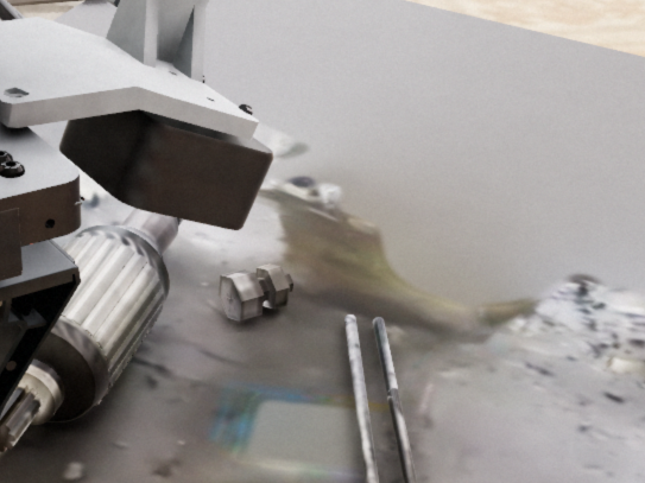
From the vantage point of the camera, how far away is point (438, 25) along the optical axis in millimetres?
1004

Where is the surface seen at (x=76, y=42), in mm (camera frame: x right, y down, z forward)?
(-62, -50, 381)

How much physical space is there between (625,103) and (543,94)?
0.165 ft

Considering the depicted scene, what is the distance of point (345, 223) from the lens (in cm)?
77.9

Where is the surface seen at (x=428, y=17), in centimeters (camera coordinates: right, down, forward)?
(7.2, -15.1, 101.5)

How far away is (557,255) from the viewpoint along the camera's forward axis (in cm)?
76.1

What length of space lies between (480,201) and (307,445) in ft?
0.761

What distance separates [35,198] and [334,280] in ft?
1.348

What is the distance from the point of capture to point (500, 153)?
853 mm

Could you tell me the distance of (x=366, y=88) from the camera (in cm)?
91.7

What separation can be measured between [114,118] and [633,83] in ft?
2.031

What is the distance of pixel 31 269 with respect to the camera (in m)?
0.349

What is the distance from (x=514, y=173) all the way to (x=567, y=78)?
135 mm

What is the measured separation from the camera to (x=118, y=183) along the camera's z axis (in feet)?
1.221

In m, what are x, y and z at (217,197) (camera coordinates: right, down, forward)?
(-0.027, -0.011, 0.385)

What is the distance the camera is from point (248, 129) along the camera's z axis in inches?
15.01

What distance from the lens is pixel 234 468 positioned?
1.993ft
